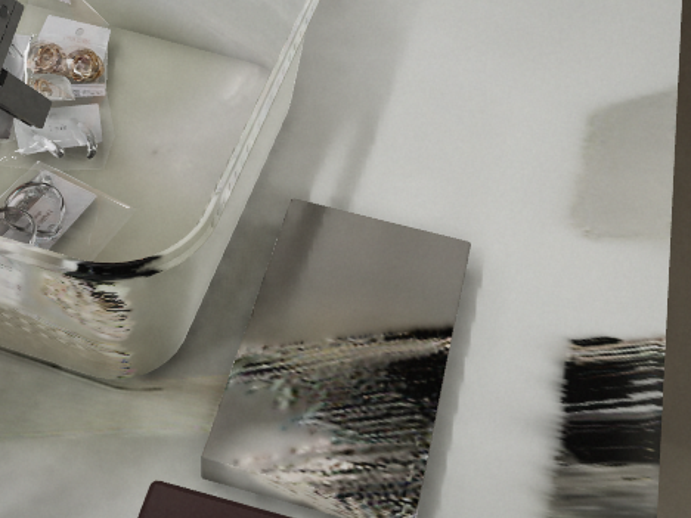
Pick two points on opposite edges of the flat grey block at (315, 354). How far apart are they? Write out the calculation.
Real size: about 10.6 cm
Endpoints: (243, 334), (441, 389)
Apparent size = sqrt((441 - 243)^2 + (389 - 334)^2) = 205 px
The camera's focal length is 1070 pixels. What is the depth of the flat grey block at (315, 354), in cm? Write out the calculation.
Distance = focal length * real size / apparent size = 1070 * 10.6 / 205 = 55.3 cm
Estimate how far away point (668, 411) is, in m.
1.884
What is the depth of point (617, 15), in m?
0.788
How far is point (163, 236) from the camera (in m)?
0.626
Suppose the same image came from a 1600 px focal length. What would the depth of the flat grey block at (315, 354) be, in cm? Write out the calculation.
Distance = focal length * real size / apparent size = 1600 * 10.6 / 205 = 82.7 cm
